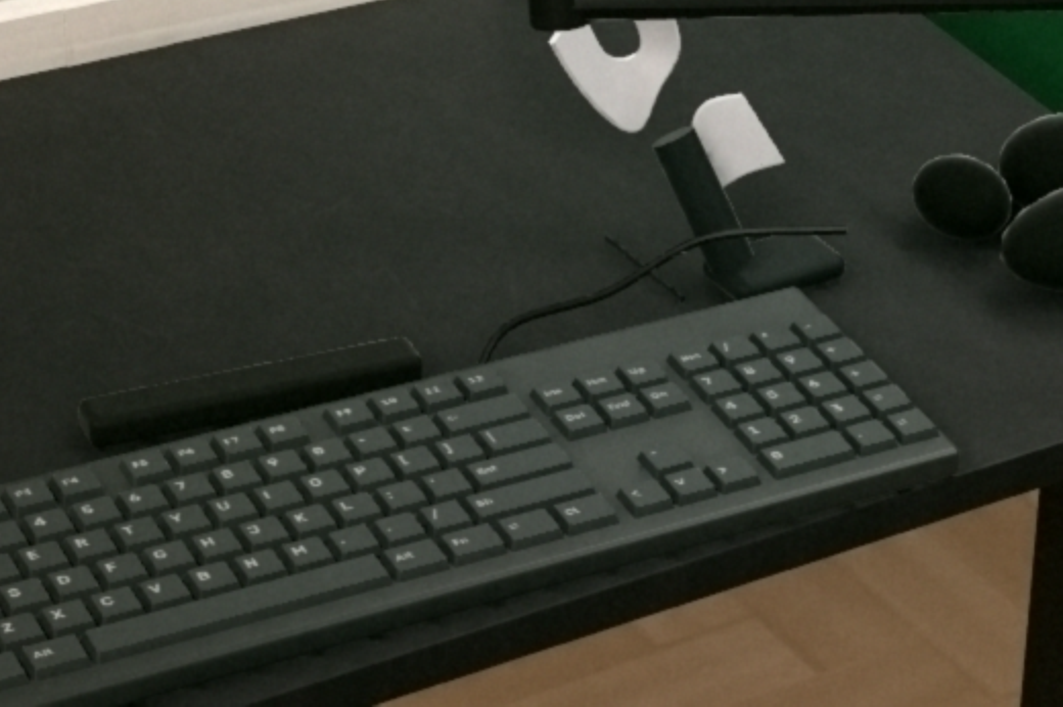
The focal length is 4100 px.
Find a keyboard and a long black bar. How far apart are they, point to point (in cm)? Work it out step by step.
Keyboard: pixel (99, 542), depth ≈ 152.7 cm
Long black bar: pixel (131, 413), depth ≈ 161.8 cm
Gap in the image plane ≈ 4.4 cm
Depth gap = 161.8 − 152.7 = 9.1 cm
Straight-line distance = √(gap in the image plane² + depth gap²) = √(4.4² + 9.1²) = 10.1 cm
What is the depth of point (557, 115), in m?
1.873
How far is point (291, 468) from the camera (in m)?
1.573
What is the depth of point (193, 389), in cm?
163.4
